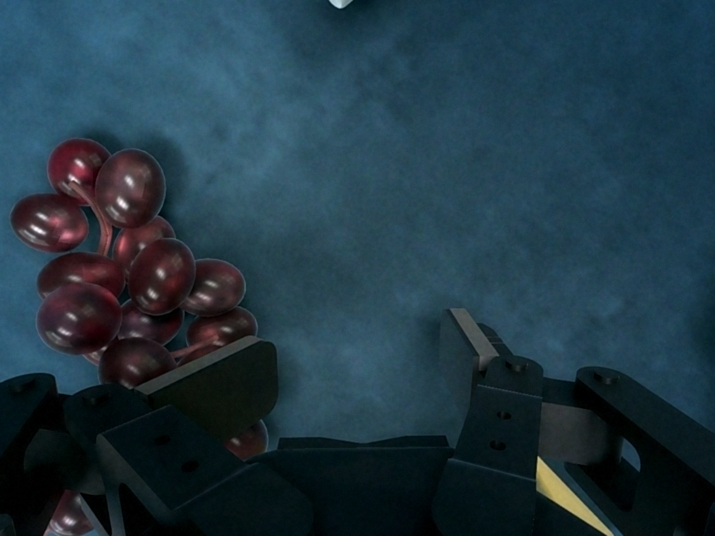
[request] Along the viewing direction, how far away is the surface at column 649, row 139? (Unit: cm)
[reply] 15.3 cm.
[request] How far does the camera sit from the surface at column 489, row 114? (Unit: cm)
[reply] 14.9 cm.
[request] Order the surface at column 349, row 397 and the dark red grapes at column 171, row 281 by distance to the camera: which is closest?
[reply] The dark red grapes at column 171, row 281.
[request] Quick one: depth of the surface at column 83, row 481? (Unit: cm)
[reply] 9.6 cm.
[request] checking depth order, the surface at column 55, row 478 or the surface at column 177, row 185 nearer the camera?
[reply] The surface at column 55, row 478.
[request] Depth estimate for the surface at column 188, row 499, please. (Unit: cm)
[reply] 6.3 cm.
